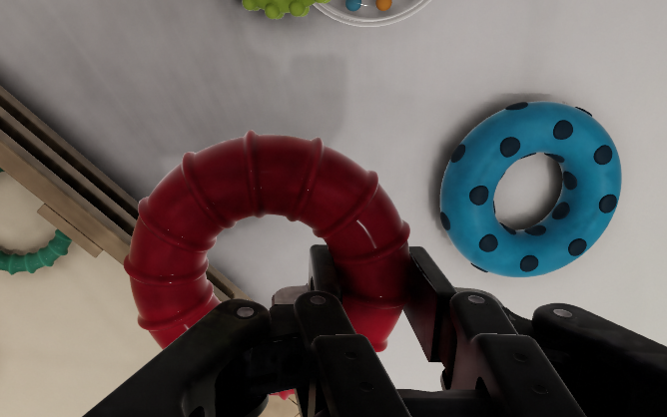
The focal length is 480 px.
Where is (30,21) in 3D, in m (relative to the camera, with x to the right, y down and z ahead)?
(-0.141, -0.087, 0.208)

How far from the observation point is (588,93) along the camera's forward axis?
0.283 metres

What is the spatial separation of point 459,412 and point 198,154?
0.098m

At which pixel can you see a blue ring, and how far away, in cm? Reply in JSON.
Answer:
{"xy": [602, 171], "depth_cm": 26.6}

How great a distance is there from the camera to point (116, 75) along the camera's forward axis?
0.223 m

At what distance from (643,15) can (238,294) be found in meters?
0.261

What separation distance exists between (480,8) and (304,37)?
9.1 centimetres

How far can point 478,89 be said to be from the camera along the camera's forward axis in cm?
26.8

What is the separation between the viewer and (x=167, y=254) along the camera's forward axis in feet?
0.469

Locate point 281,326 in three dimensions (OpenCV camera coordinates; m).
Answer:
(-0.014, 0.029, 0.120)

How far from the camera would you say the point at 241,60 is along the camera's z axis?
0.235m

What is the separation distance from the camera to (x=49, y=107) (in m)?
0.220

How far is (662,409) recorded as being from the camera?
0.106 metres

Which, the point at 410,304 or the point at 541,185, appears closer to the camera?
the point at 410,304

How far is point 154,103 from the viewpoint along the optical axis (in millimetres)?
231

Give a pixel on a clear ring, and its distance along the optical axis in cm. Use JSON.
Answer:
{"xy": [362, 2], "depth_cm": 21.9}

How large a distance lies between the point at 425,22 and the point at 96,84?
0.167 m

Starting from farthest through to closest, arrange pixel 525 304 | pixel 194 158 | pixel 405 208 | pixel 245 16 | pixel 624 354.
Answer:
1. pixel 525 304
2. pixel 405 208
3. pixel 245 16
4. pixel 194 158
5. pixel 624 354

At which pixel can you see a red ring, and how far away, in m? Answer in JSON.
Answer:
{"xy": [372, 270], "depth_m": 0.151}

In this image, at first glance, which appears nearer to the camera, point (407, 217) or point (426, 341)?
point (426, 341)
